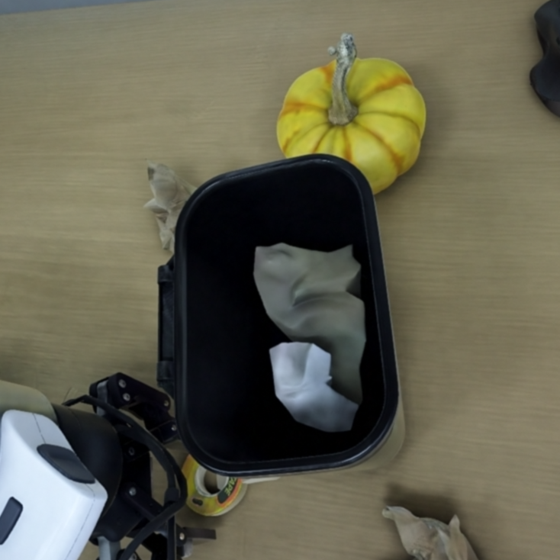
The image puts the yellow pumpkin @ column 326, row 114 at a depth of 0.534 meters.
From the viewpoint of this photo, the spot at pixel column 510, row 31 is 0.585 meters away.
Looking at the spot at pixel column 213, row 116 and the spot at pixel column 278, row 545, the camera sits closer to the spot at pixel column 278, row 545.
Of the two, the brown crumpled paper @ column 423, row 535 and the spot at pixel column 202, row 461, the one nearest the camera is the spot at pixel column 202, row 461.
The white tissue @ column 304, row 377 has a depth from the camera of 0.434 meters.
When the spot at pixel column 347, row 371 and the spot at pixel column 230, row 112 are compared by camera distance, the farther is the spot at pixel column 230, row 112.
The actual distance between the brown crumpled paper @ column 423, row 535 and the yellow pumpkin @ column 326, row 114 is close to 0.335 meters.
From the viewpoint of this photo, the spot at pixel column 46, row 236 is 0.656 meters away.
